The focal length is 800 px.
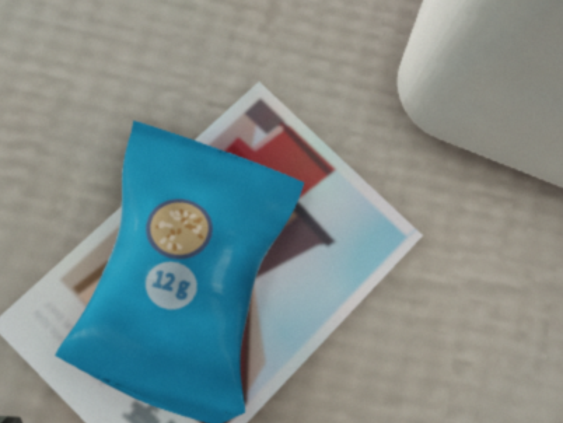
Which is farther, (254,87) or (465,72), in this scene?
(254,87)

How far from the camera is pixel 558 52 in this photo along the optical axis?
24.9 cm

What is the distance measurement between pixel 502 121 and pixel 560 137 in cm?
2.2

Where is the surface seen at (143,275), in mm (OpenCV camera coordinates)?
(-49, 22, 283)

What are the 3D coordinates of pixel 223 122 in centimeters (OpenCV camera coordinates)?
(-2.4, -3.7, 33.1)

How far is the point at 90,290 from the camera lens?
305 millimetres

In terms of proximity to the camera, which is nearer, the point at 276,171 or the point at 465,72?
the point at 465,72

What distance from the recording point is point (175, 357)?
11.27 inches

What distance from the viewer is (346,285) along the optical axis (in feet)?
1.046

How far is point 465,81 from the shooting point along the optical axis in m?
0.286

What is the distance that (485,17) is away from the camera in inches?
9.86

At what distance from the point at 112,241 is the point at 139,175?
3.0 centimetres

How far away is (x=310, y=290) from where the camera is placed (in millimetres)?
316

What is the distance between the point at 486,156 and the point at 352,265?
0.241 feet

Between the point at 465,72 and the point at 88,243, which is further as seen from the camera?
the point at 88,243

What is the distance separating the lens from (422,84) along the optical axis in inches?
12.22
